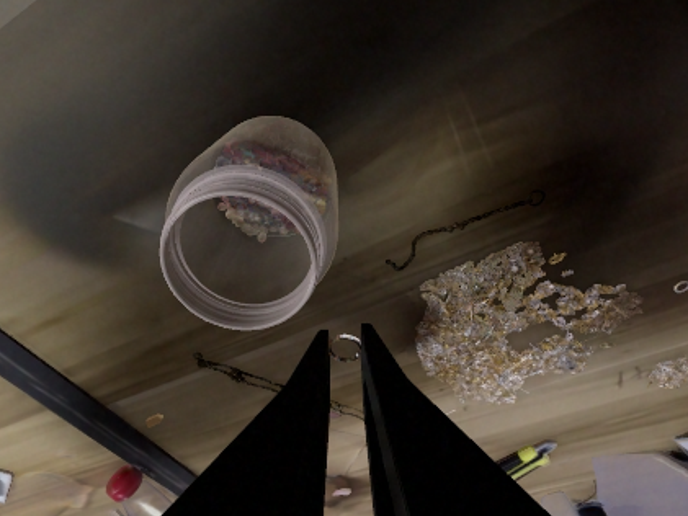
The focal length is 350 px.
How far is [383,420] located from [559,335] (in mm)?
314

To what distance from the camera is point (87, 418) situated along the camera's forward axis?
364mm

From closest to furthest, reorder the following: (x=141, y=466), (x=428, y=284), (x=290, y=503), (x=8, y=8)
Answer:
1. (x=290, y=503)
2. (x=428, y=284)
3. (x=141, y=466)
4. (x=8, y=8)

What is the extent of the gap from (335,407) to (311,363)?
0.986 ft

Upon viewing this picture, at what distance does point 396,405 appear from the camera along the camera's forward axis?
6.6cm

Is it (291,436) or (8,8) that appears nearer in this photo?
(291,436)

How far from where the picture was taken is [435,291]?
286mm

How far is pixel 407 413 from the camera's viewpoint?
63 millimetres

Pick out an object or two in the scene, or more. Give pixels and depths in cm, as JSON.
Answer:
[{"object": "clear jar", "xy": [257, 284], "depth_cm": 20.1}, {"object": "translucent plastic sheet", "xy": [652, 477], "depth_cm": 42.5}]

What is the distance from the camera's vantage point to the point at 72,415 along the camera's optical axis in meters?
0.361

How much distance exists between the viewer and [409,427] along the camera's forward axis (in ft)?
0.196

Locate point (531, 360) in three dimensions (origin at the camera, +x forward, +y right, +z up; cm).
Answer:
(32.6, 17.4, -9.4)

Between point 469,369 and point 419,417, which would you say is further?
point 469,369

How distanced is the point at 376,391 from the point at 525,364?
315 mm

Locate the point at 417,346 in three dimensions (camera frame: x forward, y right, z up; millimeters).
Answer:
(318, 67, -80)

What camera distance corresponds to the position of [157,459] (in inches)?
15.92

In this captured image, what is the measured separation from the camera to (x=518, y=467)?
411 millimetres

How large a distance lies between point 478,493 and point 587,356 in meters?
0.359
